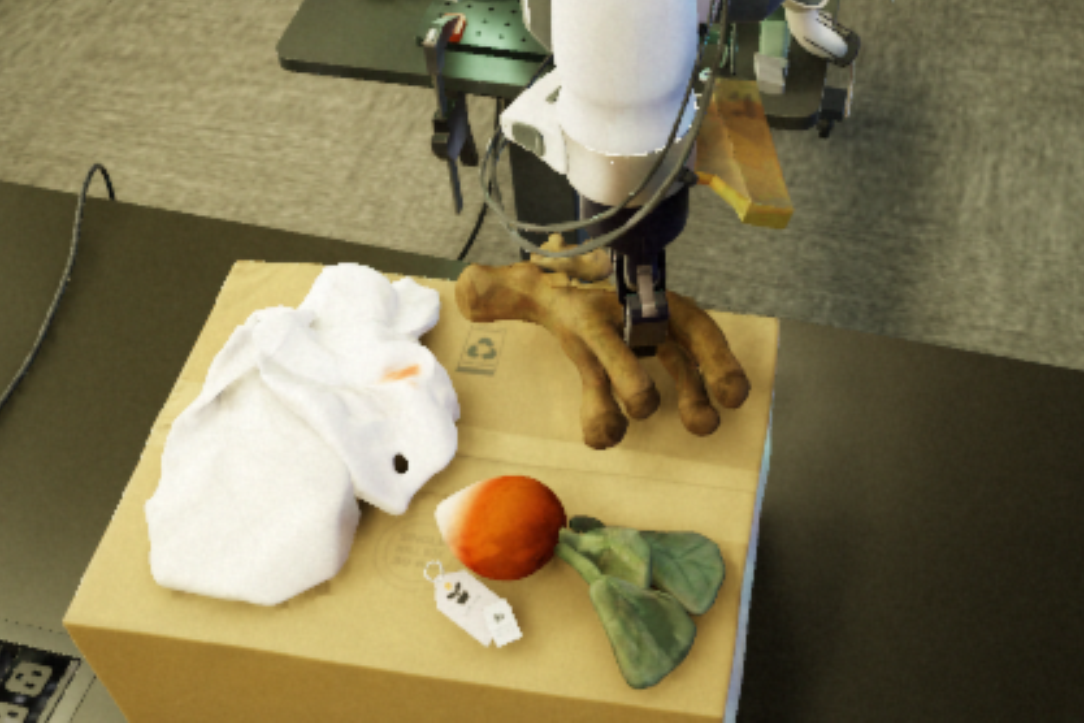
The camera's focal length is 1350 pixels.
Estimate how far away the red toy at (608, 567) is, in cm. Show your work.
Actual size ≈ 17.3 cm
Opposite edges: (487, 478), (696, 631)
Apparent size = √((696 - 487)² + (631 - 478)²) = 259 px
Distance = focal length × actual size / apparent size = 1350 × 17.3 / 259 = 90.2 cm
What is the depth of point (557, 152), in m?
0.867
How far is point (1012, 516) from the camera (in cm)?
127.1
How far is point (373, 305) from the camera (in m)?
1.055
